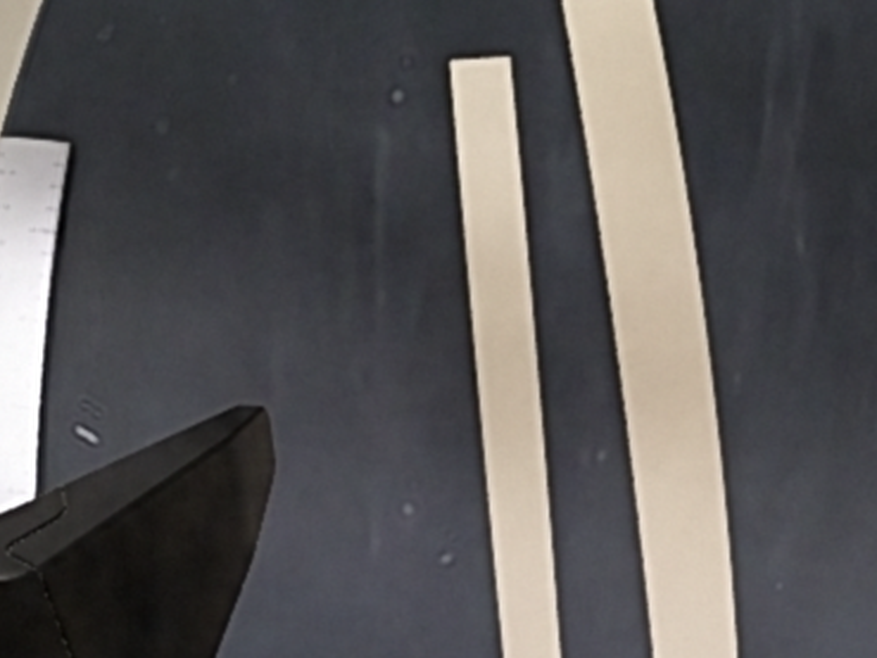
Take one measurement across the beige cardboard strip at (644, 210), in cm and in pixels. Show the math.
Actual span ≈ 2.7 cm
Edges: (596, 218), (688, 204)
Apparent span = √((688 - 596)² + (218 - 204)²) = 93 px
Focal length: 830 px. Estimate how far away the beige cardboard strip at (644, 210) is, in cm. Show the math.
Distance = focal length × actual span / apparent span = 830 × 2.7 / 93 = 24.1 cm
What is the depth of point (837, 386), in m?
0.23
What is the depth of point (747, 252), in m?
0.23
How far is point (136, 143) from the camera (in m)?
0.21
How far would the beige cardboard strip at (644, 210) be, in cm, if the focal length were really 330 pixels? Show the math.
Distance = focal length × actual span / apparent span = 330 × 2.7 / 93 = 9.6 cm
